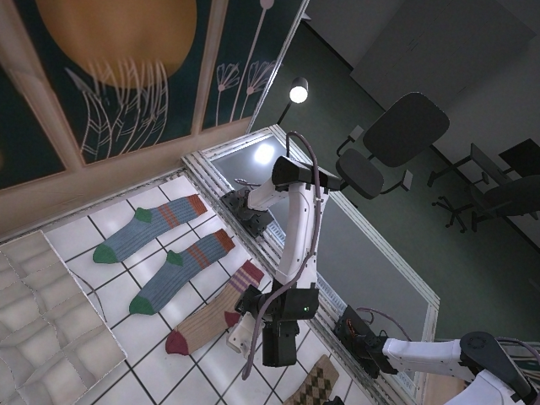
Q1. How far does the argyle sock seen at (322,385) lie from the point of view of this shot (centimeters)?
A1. The argyle sock seen at (322,385) sits about 60.2 centimetres away.

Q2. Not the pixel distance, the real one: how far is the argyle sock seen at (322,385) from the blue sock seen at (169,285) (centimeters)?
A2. 53.2 centimetres or so.

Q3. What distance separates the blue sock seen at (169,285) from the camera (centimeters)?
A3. Around 56.4 centimetres.

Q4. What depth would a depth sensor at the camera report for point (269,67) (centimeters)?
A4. It's roughly 73.1 centimetres from the lens.

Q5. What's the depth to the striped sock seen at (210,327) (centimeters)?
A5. Close to 55.3 centimetres.

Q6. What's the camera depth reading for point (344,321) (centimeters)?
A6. Its depth is about 72.3 centimetres.

